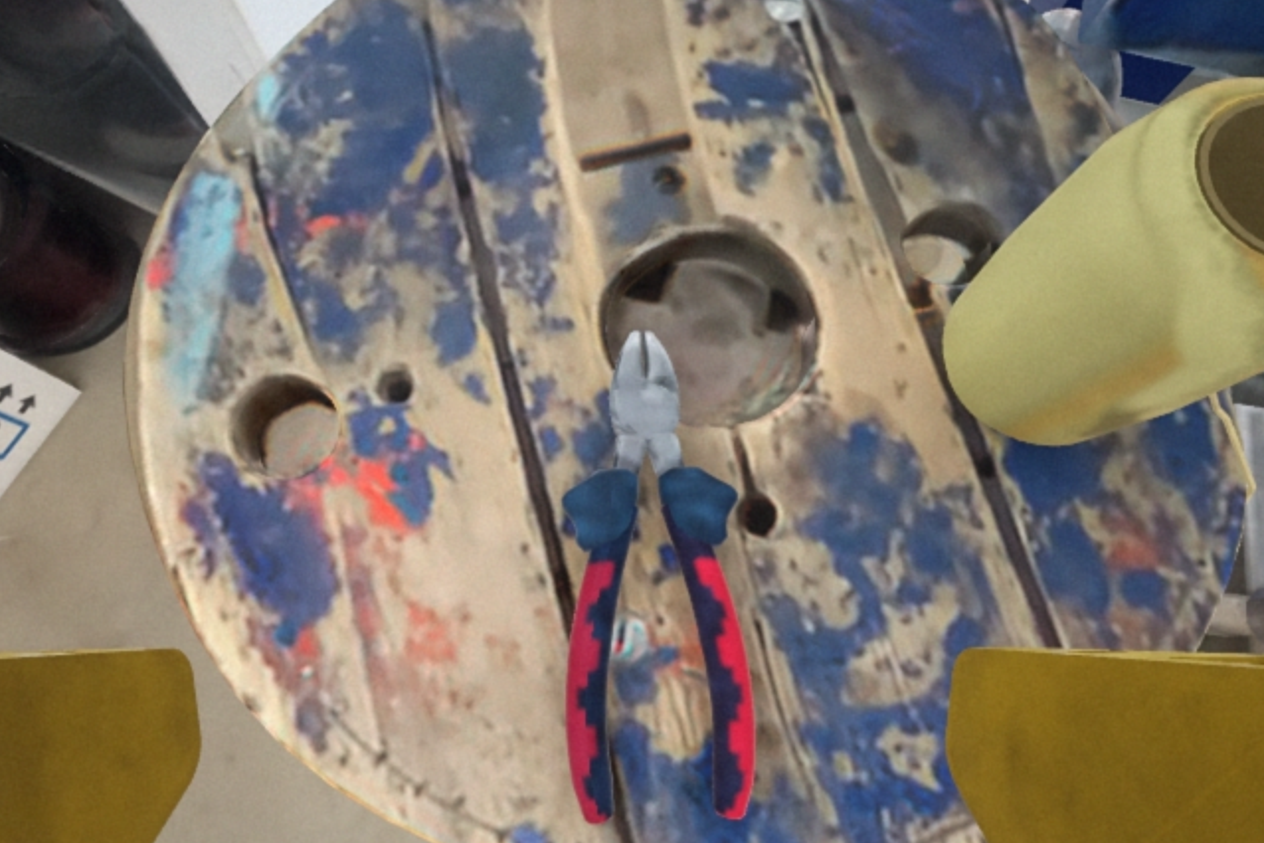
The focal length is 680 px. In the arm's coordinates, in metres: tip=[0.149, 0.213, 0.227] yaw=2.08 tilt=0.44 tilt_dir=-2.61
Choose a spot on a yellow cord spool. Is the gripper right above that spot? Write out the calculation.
Yellow cord spool: at (1148, 276)
Going straight down, the gripper lands at: (595, 680)
Error right in the picture ≈ 0.137 m
Error up in the picture ≈ 0.098 m
Picture right, in the arm's axes = (cos(yaw), sin(yaw)) = (cos(2.08), sin(2.08)) = (-0.487, 0.873)
Picture up, in the arm's axes = (-sin(yaw), cos(yaw)) = (-0.873, -0.487)
Move = error right × picture right + error up × picture up = 0.137 × (-0.487, 0.873) + 0.098 × (-0.873, -0.487) = (-0.152, 0.072) m
Goal = tip + move = (0.149, 0.213) + (-0.152, 0.072) = (-0.003, 0.285) m
Distance to move = √((-0.152)² + 0.072²) = 0.168 m
Lined up (within 0.02 m)? 0.168 ≥ 0.02, so no
